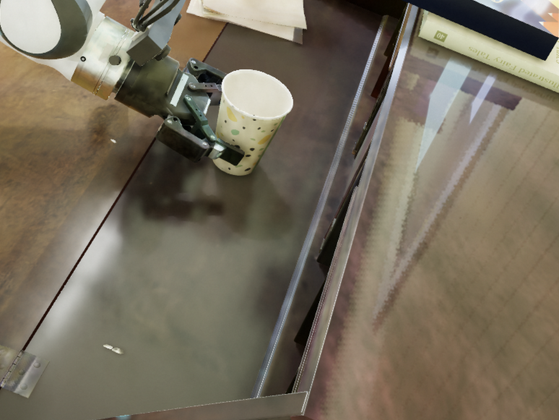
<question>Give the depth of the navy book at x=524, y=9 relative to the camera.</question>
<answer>90.6 cm.</answer>
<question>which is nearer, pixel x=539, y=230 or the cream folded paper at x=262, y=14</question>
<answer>Pixel x=539, y=230.</answer>
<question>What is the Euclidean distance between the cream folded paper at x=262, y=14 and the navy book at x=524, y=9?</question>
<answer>51.5 cm.</answer>
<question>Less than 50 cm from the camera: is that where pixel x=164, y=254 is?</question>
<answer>No.</answer>
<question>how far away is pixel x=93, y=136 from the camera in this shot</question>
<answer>104.1 cm.</answer>
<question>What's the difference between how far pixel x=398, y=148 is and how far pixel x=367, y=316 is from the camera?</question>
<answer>14.9 cm.</answer>
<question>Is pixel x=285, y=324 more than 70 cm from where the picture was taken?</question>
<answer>Yes.</answer>
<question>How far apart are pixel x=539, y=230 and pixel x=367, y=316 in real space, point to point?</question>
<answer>21.5 cm.</answer>
